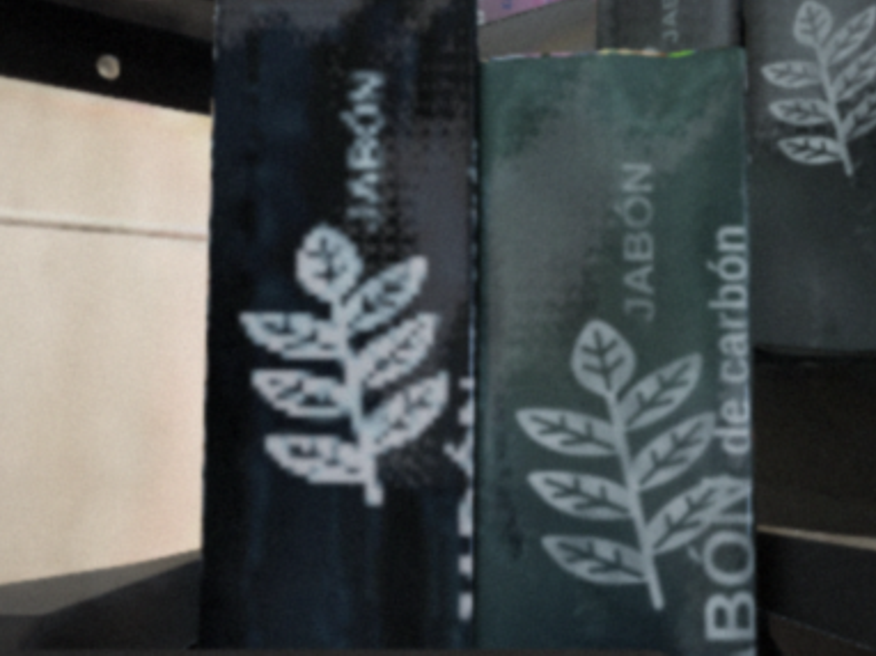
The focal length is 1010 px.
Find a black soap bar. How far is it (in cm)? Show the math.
Position in the image: (381, 271)
Opposite edges: (206, 308), (474, 311)
Span in the image = √((474 - 206)² + (311 - 308)²) = 268 px
Physical span ≈ 3.4 cm
Depth = focal length × physical span / span in the image = 1010 × 3.4 / 268 = 12.8 cm
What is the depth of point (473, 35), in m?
0.132
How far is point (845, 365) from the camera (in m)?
0.248
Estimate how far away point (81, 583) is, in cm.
10.0
